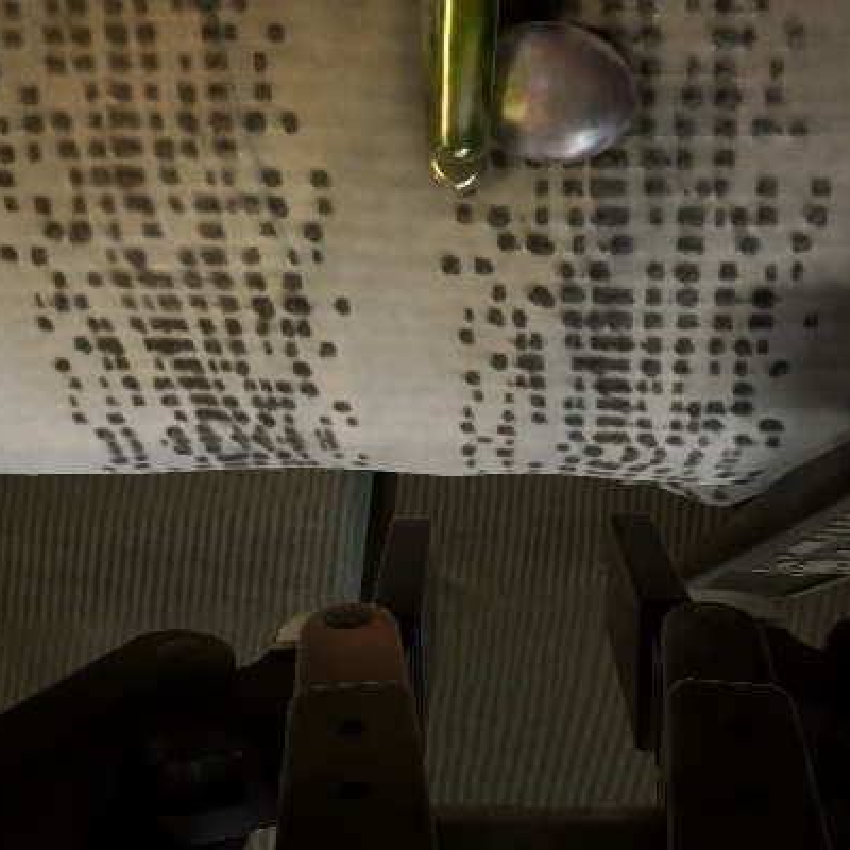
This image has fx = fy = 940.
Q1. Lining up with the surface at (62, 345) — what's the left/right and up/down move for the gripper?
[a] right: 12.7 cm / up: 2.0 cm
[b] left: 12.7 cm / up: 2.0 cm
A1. b

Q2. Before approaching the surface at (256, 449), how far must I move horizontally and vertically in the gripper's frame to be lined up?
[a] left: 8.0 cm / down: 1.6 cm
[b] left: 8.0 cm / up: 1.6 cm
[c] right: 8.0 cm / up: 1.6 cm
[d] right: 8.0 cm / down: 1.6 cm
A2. a

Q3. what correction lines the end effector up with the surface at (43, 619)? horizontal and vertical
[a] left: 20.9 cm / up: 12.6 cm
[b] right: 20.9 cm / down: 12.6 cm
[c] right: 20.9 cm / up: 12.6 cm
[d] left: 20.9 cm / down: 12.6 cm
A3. d

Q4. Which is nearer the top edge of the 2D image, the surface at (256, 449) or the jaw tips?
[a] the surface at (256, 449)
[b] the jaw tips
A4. a

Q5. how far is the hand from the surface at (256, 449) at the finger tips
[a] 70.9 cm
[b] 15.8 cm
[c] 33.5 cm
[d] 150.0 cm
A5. b

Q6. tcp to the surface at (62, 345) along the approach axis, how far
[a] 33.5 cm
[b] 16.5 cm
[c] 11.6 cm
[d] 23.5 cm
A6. c

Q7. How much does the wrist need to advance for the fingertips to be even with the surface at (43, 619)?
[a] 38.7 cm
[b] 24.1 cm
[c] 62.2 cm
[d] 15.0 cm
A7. b

